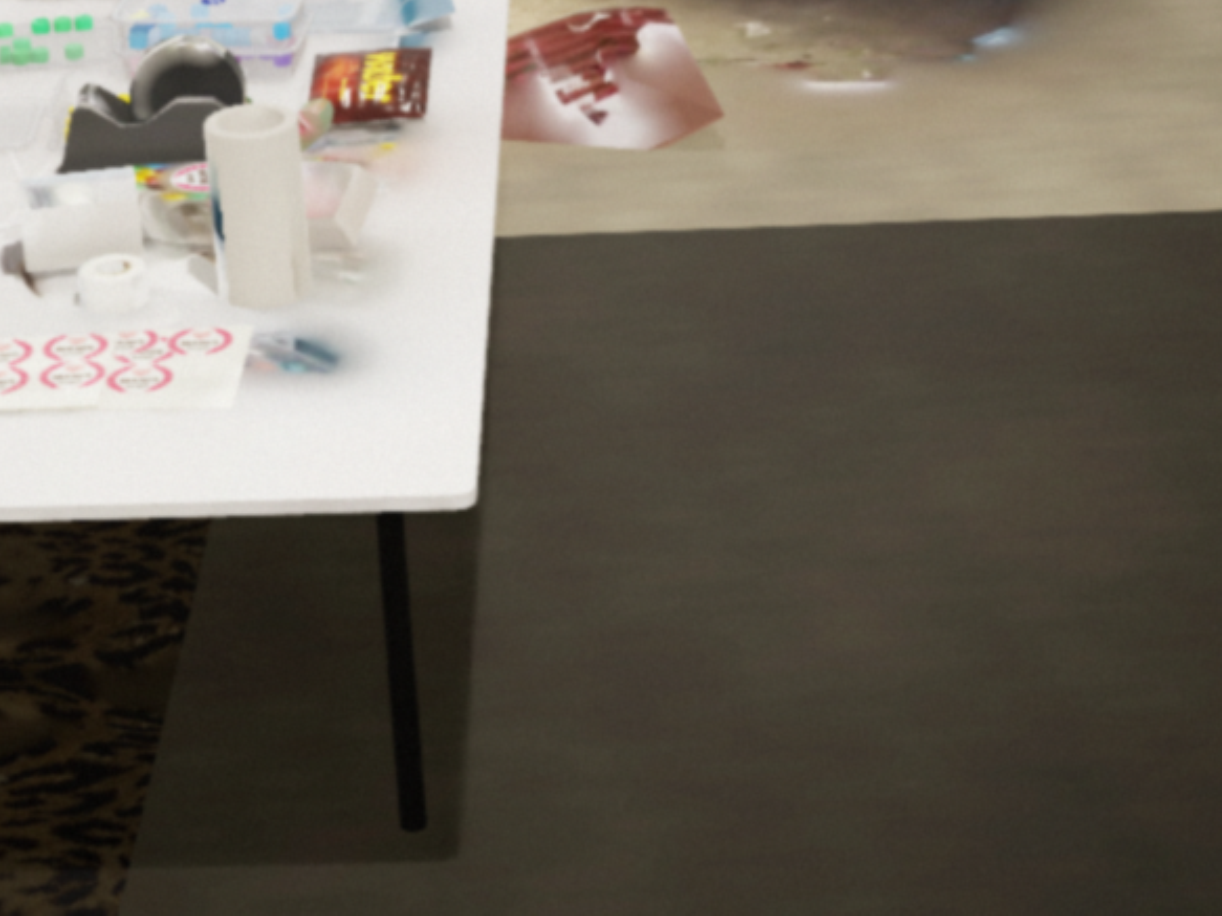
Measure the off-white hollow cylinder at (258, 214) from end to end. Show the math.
Physical span ≈ 16.6 cm
Edge pixels: (249, 103), (266, 308)
Apparent span = sqrt((266 - 249)^2 + (308 - 103)^2) = 206 px
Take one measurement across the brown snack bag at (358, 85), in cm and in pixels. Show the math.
Physical span ≈ 10.9 cm
Edge pixels: (310, 90), (429, 80)
Apparent span = sqrt((429 - 310)^2 + (90 - 80)^2) = 119 px
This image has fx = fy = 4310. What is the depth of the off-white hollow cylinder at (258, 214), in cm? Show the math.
Distance = focal length * physical span / apparent span = 4310 * 16.6 / 206 = 347.3 cm
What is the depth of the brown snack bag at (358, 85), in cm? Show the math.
Distance = focal length * physical span / apparent span = 4310 * 10.9 / 119 = 394.8 cm
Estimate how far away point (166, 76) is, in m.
3.737
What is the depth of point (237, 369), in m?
3.377
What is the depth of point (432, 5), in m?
4.053
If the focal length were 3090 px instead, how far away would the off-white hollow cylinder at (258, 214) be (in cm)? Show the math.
Distance = focal length * physical span / apparent span = 3090 * 16.6 / 206 = 249.0 cm
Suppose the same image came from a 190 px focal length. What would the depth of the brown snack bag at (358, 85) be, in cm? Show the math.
Distance = focal length * physical span / apparent span = 190 * 10.9 / 119 = 17.4 cm
